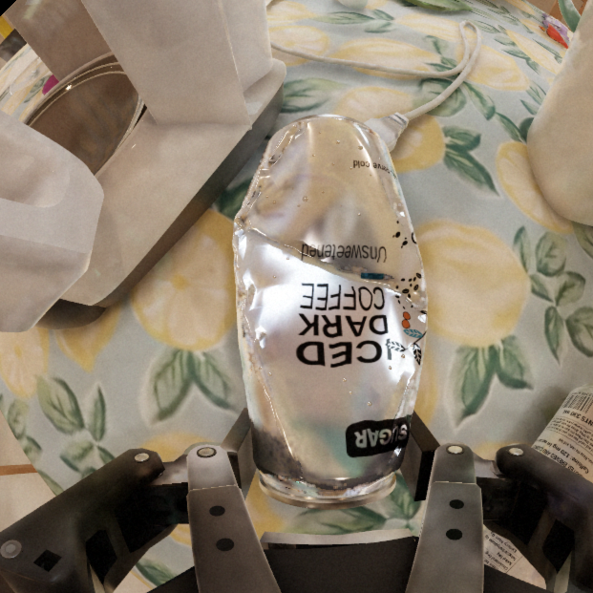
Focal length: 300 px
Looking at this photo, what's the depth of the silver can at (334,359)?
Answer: Approximately 10.0cm.
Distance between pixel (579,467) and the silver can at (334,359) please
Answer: 12.8cm or so.
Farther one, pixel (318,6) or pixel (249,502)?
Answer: That's pixel (318,6).
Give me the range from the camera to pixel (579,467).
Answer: Roughly 7.8cm.
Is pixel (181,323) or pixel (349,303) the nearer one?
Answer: Pixel (349,303) is closest.
